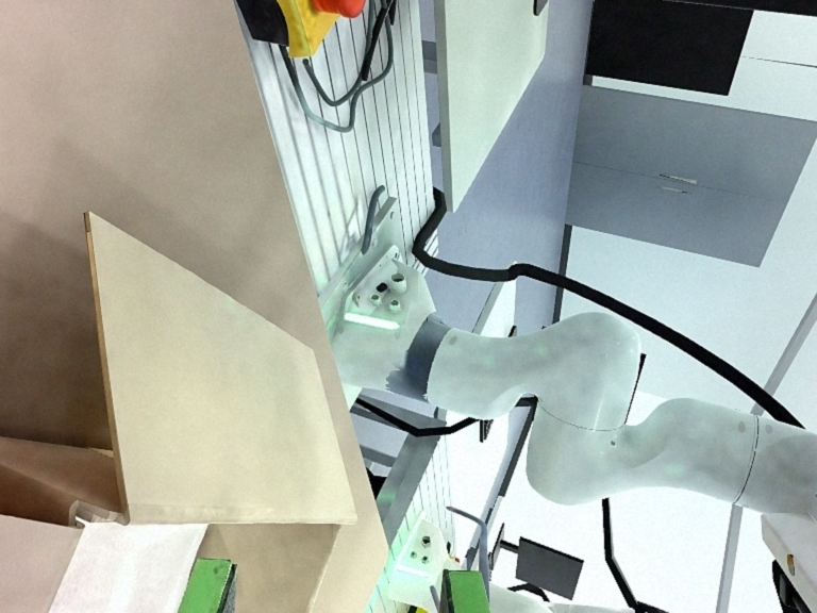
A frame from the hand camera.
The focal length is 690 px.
fingers-to-pixel [101, 239] vertical offset, gripper frame (millimeters; use signs: + is down) = -52
gripper-frame in-plane TCP move to pixel [214, 226] (millimeters; positive means left and down) = 82, -35
forward gap from the fingertips along the approach axis to pixel [101, 239] (millimeters) = 152
side offset from the fingertips to pixel [101, 239] (millimeters; use signs: + is left) = 97
pixel [45, 487] observed depth (millimeters) = 235
